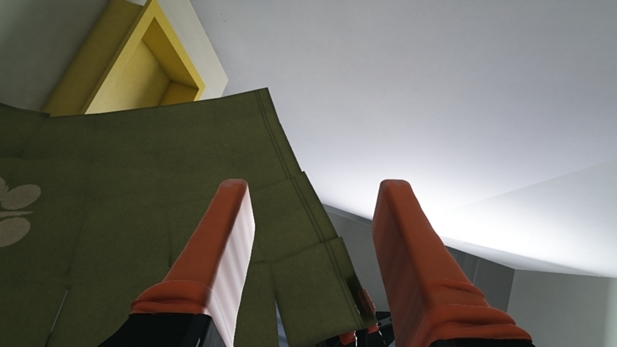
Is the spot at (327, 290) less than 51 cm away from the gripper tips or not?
yes

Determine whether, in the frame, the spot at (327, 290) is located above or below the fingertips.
below

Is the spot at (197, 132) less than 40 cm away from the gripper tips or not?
yes

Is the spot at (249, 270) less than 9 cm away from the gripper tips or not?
no

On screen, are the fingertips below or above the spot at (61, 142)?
below

